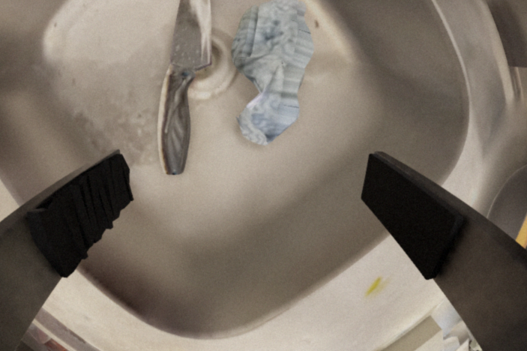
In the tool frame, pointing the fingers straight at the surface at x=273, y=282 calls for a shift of 2.0cm right and 14.2cm down.
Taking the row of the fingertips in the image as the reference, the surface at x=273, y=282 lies below it.
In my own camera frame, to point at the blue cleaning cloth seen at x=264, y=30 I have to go up.
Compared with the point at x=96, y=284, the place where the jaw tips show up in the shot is higher.
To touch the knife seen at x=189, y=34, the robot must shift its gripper 6.8cm left, 9.6cm up and 20.7cm forward.
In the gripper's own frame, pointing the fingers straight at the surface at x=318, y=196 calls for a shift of 8.1cm right and 9.5cm down.
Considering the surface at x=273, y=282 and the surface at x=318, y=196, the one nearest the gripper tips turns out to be the surface at x=273, y=282.
